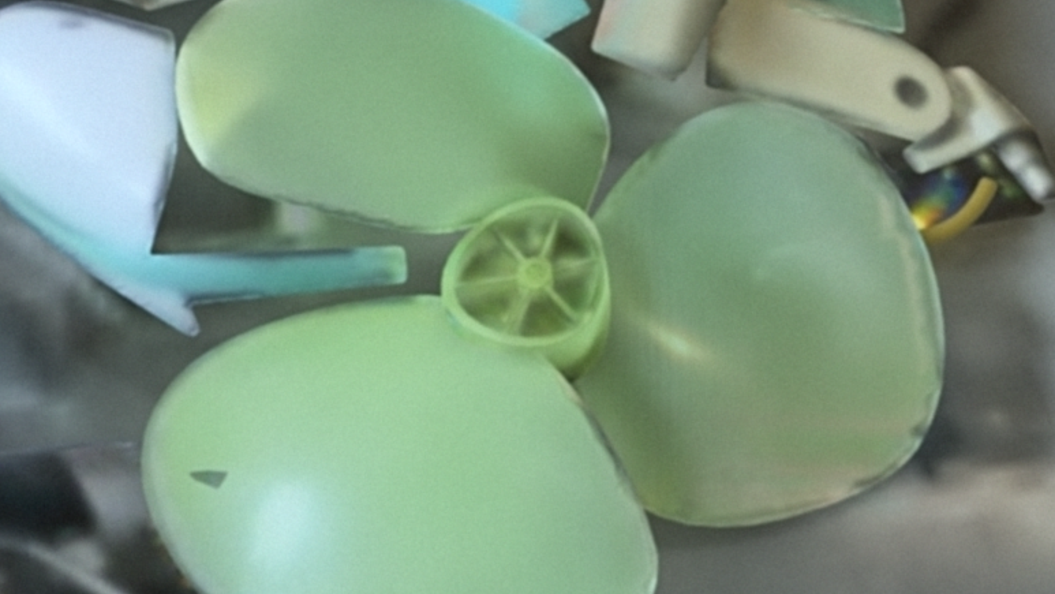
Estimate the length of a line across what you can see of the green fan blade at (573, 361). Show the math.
True span ≈ 30.5 cm
Edges: (245, 332), (938, 395)
Apparent span = √((938 - 245)² + (395 - 332)²) = 696 px
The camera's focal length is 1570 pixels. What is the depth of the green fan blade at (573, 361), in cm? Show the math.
Distance = focal length × true span / apparent span = 1570 × 30.5 / 696 = 68.8 cm
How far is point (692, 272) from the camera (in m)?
0.708
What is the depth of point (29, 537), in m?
0.643
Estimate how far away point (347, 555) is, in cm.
60.4
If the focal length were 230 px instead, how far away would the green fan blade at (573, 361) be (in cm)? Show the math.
Distance = focal length × true span / apparent span = 230 × 30.5 / 696 = 10.1 cm
